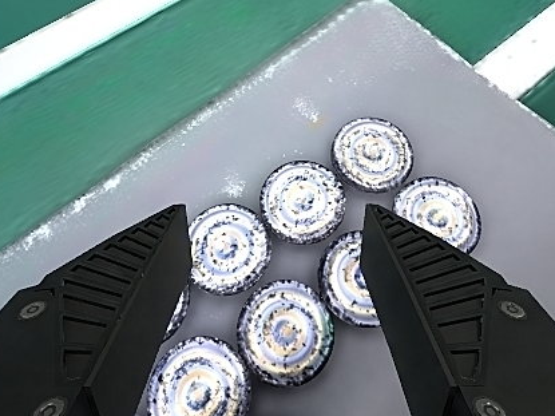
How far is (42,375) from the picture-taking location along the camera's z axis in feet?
0.215

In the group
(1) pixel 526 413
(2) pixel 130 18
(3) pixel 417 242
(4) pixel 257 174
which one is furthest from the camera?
(2) pixel 130 18

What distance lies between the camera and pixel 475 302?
81 millimetres

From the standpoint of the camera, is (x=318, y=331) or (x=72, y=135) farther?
(x=72, y=135)

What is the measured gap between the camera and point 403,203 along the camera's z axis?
0.595 ft

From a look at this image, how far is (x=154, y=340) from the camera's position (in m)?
0.096

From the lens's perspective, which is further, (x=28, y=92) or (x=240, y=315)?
(x=28, y=92)

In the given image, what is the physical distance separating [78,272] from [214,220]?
9.1 centimetres

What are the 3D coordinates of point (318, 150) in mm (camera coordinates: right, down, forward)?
(25, -36, 197)

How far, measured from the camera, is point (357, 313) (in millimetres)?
169

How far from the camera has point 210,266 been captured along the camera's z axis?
0.175 metres

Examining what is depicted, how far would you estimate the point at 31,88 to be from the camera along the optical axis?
225 millimetres

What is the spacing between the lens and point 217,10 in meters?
0.241

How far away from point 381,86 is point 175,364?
19.3cm

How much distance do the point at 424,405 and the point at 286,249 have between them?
0.114 meters

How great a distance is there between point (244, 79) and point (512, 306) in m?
0.184

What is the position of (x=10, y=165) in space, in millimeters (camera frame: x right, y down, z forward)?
(-169, -28, 210)
